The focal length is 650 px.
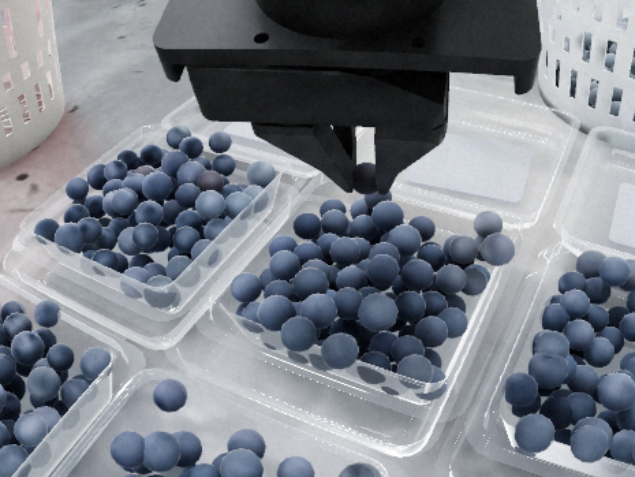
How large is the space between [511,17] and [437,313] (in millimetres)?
134

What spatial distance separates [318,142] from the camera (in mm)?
191

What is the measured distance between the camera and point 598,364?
23.8 centimetres

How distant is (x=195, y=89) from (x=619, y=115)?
11.30 inches

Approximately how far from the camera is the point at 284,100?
0.578 ft

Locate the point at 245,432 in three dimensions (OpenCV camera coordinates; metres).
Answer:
(-0.026, 0.068, 0.223)

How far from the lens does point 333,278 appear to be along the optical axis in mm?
276

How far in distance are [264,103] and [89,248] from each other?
177 mm

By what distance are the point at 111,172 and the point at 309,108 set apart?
0.184 metres

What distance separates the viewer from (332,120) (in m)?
0.178

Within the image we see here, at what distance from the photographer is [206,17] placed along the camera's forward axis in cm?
16.8

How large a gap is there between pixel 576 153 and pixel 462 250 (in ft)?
0.498

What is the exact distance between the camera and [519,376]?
0.217m

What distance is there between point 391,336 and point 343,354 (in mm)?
32

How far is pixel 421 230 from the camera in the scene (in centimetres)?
29.3

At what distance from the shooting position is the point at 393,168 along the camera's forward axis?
8.34 inches

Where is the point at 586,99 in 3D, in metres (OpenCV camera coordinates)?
(0.165, -0.086, 0.371)

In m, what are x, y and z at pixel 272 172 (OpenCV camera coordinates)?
(-0.023, -0.033, 0.334)
